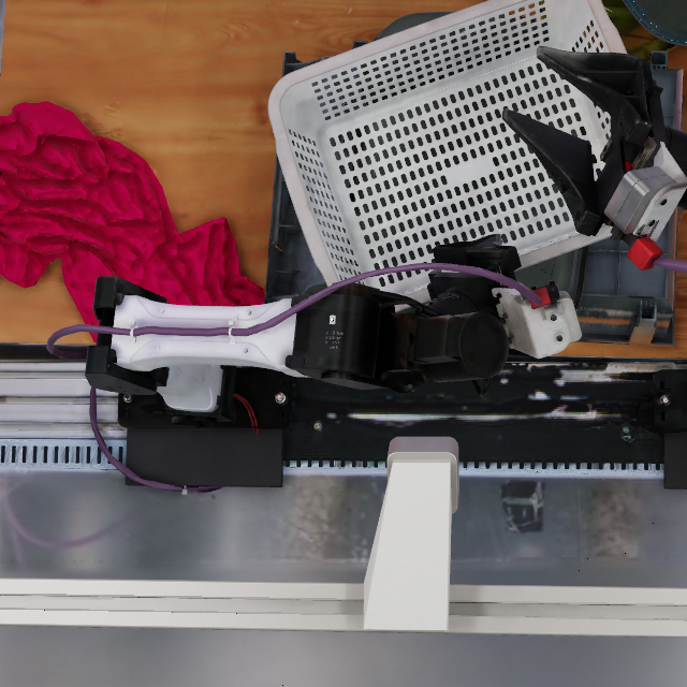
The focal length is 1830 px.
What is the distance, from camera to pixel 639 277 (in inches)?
75.68

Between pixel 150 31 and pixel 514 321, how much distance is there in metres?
0.769

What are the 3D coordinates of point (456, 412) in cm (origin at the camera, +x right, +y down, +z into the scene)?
(12.9, 7.9, 208.3)

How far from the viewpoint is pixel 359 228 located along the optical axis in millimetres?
1889

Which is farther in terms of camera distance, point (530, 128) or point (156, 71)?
point (156, 71)

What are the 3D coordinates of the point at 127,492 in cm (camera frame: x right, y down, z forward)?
(-24.9, 17.1, 210.4)

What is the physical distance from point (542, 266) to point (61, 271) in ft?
1.999

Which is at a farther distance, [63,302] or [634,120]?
[63,302]

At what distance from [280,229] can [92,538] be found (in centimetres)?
41.8

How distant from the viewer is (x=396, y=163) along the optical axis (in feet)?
6.228

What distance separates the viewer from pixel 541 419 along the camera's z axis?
2.072 meters

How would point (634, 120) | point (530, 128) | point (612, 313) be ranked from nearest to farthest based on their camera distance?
point (634, 120)
point (530, 128)
point (612, 313)

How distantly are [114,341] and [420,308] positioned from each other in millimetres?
279

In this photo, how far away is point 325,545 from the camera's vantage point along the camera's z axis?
6.796 feet

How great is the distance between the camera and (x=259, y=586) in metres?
1.135

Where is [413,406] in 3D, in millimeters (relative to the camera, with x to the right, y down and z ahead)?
(80, 72, 2089)

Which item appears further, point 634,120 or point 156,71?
point 156,71

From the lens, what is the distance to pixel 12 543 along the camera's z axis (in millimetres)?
2108

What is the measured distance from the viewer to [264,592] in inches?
44.65

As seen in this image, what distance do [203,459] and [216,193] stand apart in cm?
31.7

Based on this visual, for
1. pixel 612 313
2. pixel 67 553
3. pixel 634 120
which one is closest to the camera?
pixel 634 120

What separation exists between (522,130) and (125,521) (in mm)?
849

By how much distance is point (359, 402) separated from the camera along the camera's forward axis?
2.096 metres
